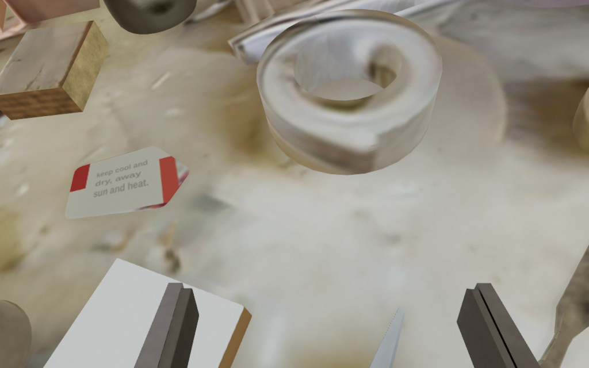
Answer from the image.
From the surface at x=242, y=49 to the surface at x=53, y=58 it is 6.6 in.
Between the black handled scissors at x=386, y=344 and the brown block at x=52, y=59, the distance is 13.7 in.
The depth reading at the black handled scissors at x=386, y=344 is 7.3 in.
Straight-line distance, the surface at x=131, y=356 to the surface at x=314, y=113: 6.4 in.
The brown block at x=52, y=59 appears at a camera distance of 12.8 in.
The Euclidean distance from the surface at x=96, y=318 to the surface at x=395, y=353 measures 6.2 in.
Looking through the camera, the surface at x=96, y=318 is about 7.8 in away.
